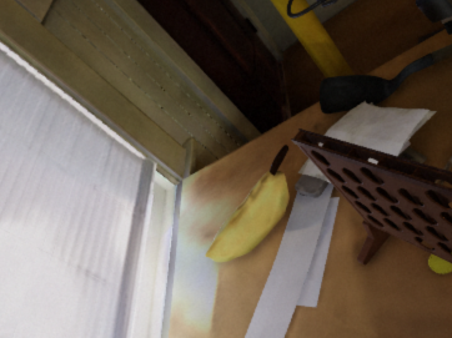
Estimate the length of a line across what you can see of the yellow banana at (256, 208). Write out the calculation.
Actual span: about 7.0 cm
Edge pixels: (244, 199), (276, 224)
Apparent span = sqrt((276 - 244)^2 + (224 - 199)^2) = 41 px
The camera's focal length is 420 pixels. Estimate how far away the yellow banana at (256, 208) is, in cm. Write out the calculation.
Distance = focal length * actual span / apparent span = 420 * 7.0 / 41 = 71.7 cm
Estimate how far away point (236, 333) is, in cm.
70.1
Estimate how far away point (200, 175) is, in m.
1.009
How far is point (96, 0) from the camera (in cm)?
116.5
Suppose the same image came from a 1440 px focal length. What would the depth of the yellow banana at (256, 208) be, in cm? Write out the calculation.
Distance = focal length * actual span / apparent span = 1440 * 7.0 / 41 = 245.9 cm
